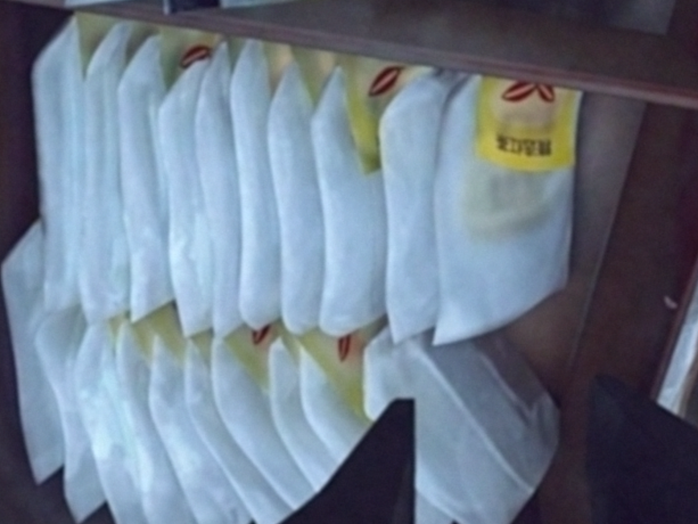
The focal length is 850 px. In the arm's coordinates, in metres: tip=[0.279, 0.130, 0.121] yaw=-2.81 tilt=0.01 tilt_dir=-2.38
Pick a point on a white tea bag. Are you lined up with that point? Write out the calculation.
White tea bag: pixel (518, 197)
Where the gripper would land: (476, 235)
Offset right in the picture ~ 0.009 m
Offset up in the picture ~ 0.004 m
Picture right, in the arm's axes = (cos(yaw), sin(yaw)) = (cos(-2.81), sin(-2.81)) = (-0.946, -0.326)
Picture up, in the arm's axes = (-sin(yaw), cos(yaw)) = (0.326, -0.946)
Move = offset right * picture right + offset up * picture up = 0.009 * (-0.946, -0.326) + 0.004 * (0.326, -0.946) = (-0.007, -0.007) m
New position = tip + move = (0.279, 0.130) + (-0.007, -0.007) = (0.272, 0.123) m
Length of the move = sqrt((-0.007)**2 + (-0.007)**2) = 0.010 m
Lined up (within 0.02 m)? 0.010 < 0.02, so yes
